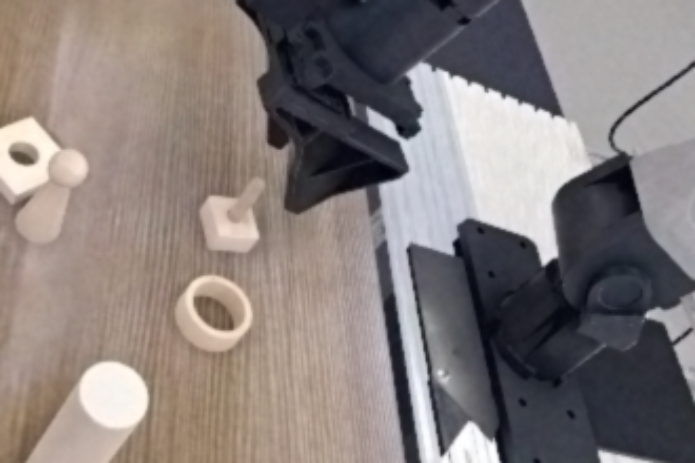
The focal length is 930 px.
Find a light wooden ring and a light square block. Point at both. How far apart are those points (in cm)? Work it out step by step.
Light wooden ring: at (194, 329), depth: about 50.2 cm
Light square block: at (222, 240), depth: about 55.6 cm
Offset in the image plane: about 4.3 cm
Depth offset = 55.6 - 50.2 = 5.4 cm
Distance = sqrt(offset in the image plane^2 + depth offset^2) = sqrt(4.3^2 + 5.4^2) = 6.9 cm
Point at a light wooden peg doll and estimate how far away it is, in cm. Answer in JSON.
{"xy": [62, 179], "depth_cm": 47.2}
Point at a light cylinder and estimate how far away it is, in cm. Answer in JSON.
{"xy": [72, 440], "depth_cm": 36.5}
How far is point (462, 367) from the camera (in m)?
0.603
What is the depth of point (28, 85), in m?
0.576
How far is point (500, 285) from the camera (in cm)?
65.8
